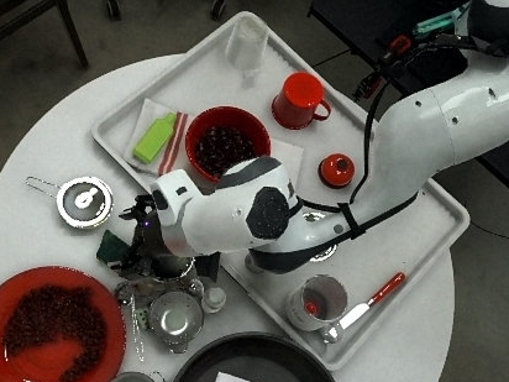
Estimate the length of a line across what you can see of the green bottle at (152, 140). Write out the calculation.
Actual size ~ 9.7 cm
Edge pixels: (140, 158), (169, 119)
Size in pixels = sqrt((169 - 140)**2 + (158 - 119)**2) = 49 px
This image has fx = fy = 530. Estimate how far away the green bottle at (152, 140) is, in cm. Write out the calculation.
Distance = focal length * actual size / size in pixels = 530 * 9.7 / 49 = 104.9 cm
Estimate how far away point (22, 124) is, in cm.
182.2
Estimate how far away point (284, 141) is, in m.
1.080
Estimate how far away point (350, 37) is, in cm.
110.0
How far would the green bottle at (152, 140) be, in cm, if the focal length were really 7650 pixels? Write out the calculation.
Distance = focal length * actual size / size in pixels = 7650 * 9.7 / 49 = 1514.4 cm
